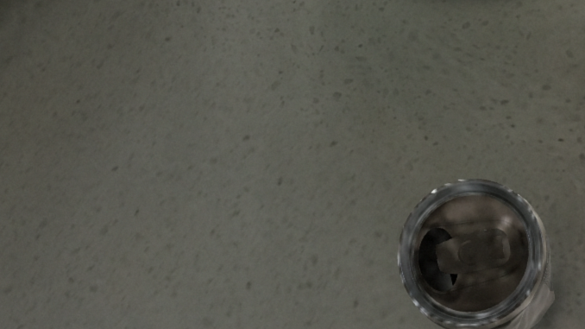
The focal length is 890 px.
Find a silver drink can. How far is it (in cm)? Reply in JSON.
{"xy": [492, 264], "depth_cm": 32.4}
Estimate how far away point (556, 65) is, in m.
0.491
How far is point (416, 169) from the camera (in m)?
0.494
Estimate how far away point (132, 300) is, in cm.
51.1
